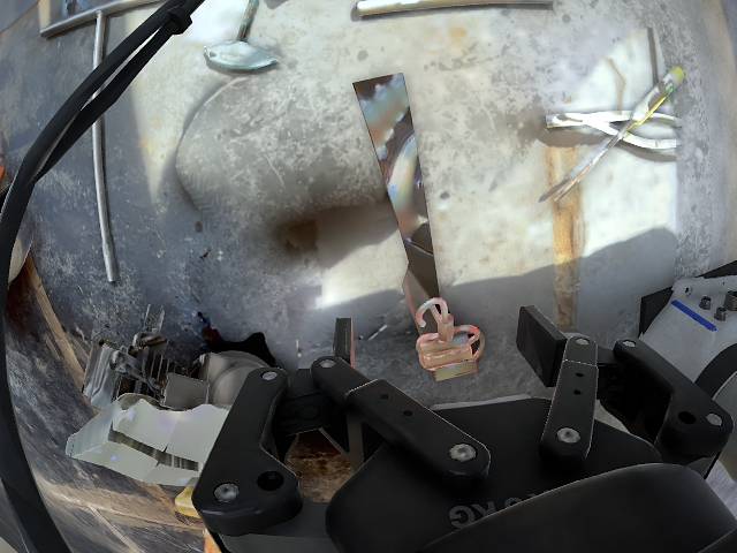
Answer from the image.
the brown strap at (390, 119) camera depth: 30.8 centimeters
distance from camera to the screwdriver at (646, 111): 26.7 centimeters
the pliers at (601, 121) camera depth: 28.8 centimeters
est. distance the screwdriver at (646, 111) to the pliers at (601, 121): 5.3 centimeters
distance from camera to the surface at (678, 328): 32.6 centimeters
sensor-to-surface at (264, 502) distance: 6.3 centimeters
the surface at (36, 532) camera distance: 2.1 centimeters
